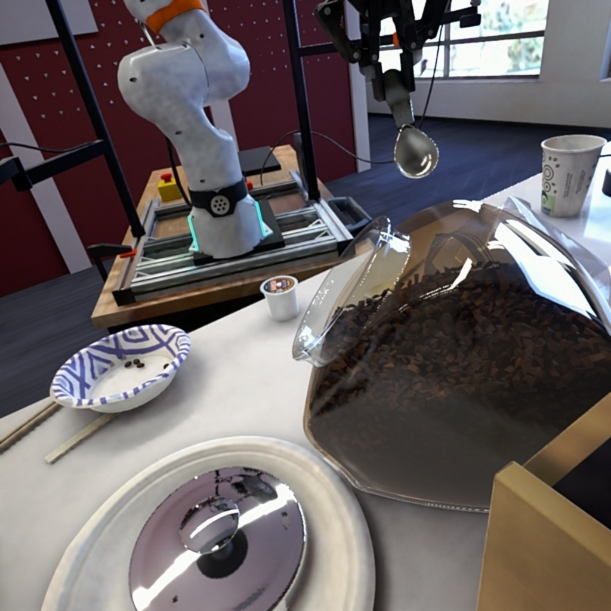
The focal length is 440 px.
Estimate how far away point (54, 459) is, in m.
0.426
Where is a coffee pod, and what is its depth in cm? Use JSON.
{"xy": [278, 299], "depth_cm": 56.0}
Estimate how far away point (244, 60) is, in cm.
81.0
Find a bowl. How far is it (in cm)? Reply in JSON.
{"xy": [83, 378], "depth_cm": 50.7}
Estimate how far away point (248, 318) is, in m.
0.597
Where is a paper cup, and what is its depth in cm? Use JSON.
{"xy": [570, 192], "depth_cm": 68.9}
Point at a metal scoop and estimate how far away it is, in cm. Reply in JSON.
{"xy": [414, 162], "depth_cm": 48.4}
